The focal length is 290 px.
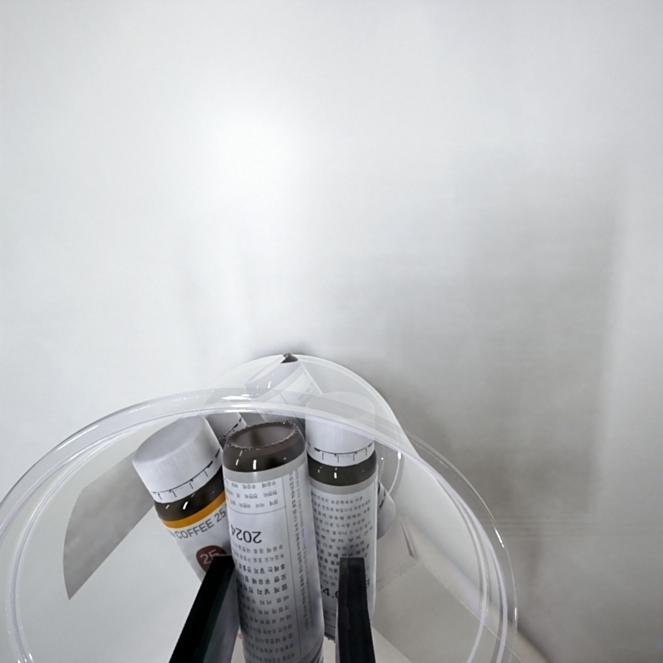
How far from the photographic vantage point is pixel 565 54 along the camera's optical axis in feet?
0.34

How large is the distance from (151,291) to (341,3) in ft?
0.42

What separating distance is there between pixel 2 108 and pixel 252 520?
172mm

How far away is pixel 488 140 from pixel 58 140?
16.3cm

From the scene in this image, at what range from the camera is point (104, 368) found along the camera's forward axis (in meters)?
0.13

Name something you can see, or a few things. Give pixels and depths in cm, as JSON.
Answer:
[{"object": "white bottle", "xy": [252, 500], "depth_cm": 7.4}]

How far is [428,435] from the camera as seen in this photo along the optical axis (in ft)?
0.44

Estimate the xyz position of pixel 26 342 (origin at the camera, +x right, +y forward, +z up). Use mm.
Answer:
(-132, 128, -5)

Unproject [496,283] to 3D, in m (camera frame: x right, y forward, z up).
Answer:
(0.067, 0.120, 0.020)

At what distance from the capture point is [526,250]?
0.12 m

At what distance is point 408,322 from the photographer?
0.407 ft

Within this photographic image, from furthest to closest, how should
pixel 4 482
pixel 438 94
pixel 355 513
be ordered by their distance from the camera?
pixel 4 482 > pixel 438 94 > pixel 355 513

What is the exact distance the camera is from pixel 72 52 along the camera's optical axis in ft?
0.35

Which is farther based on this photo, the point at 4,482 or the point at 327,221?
the point at 4,482

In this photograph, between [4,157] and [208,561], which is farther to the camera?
[4,157]

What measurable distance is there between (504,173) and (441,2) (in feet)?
0.20

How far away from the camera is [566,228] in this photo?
0.381 ft

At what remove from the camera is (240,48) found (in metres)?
0.11
